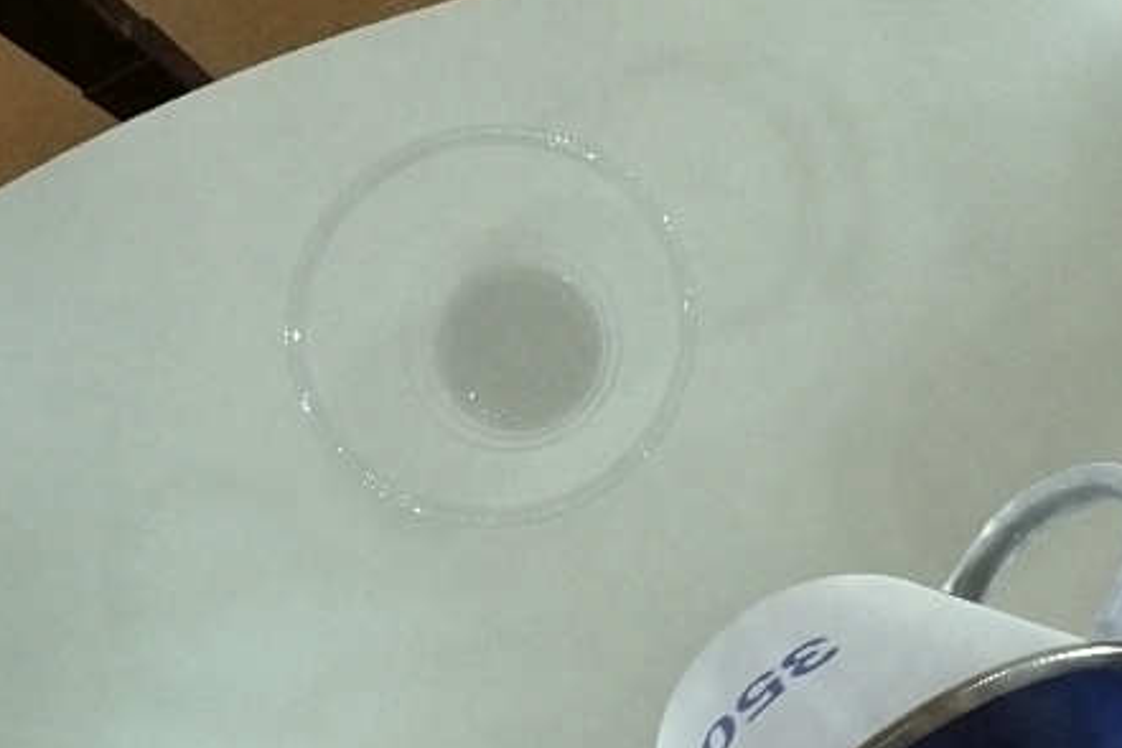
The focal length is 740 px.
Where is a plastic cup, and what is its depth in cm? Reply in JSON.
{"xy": [507, 273], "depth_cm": 24.3}
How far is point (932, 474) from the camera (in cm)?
25.2
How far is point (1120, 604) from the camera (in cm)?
9.8
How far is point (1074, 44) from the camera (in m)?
0.260
